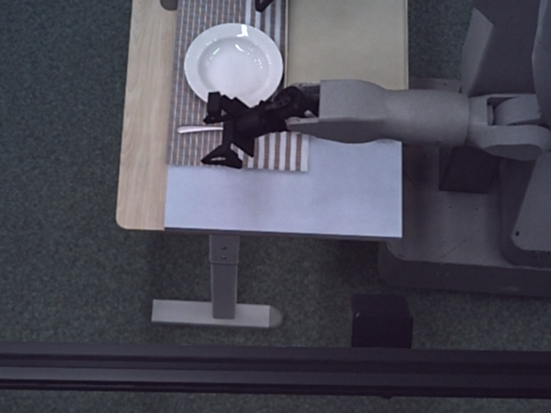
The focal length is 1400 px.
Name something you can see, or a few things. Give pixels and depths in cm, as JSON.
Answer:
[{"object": "silver table knife", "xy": [185, 128], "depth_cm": 296.4}]

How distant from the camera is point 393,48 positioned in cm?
306.4

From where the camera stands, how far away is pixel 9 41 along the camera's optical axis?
12.544 ft

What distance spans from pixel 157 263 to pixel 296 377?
222.6 cm

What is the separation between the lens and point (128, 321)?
3.52m

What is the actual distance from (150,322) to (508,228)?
3.038ft

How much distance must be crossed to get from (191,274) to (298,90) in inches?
43.39

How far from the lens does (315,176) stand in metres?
2.94

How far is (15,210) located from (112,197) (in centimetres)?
25.4

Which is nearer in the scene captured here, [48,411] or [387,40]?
[387,40]

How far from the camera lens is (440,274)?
3435 millimetres

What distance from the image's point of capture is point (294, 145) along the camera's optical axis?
2965mm

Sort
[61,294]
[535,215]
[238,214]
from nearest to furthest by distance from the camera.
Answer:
[238,214], [535,215], [61,294]

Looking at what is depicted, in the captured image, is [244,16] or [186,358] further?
[244,16]

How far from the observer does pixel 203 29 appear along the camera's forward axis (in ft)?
10.06

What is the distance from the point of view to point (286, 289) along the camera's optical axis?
3572 millimetres

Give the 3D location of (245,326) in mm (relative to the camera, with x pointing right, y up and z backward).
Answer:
(-74, -301, -3505)

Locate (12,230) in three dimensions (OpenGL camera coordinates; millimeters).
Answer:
(-679, -61, -3608)
